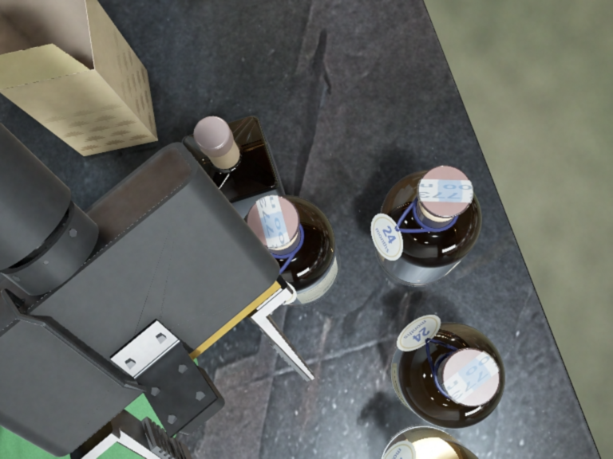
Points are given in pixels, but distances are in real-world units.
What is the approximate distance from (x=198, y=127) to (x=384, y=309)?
0.966 feet

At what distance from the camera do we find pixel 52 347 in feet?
0.945

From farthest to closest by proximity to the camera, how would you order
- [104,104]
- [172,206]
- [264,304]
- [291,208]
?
[104,104] > [291,208] > [264,304] > [172,206]

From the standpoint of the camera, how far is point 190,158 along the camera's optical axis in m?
0.295

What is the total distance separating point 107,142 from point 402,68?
359 mm

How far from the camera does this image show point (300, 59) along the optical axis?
80.8 centimetres

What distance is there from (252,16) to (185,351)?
23.89 inches

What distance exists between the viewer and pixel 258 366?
73.9 centimetres

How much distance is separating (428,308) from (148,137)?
380mm

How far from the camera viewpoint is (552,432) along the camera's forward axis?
2.308 ft

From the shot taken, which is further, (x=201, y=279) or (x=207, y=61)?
(x=207, y=61)

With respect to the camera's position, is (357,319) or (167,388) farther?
(357,319)

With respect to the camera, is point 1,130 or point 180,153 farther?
point 180,153

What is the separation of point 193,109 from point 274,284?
519 millimetres

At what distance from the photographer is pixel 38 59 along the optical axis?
579mm

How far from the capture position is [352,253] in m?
0.756

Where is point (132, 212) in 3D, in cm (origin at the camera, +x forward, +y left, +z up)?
(28.9, 7.5, 0.7)

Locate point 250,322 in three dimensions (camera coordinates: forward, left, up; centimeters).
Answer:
(74.9, 6.3, -10.5)

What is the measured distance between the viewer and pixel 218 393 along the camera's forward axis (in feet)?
1.019

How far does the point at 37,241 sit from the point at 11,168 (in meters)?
0.030

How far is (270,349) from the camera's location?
2.433ft

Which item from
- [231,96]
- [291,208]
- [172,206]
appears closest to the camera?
[172,206]

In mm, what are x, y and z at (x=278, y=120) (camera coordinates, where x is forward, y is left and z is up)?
(794, 33, 130)
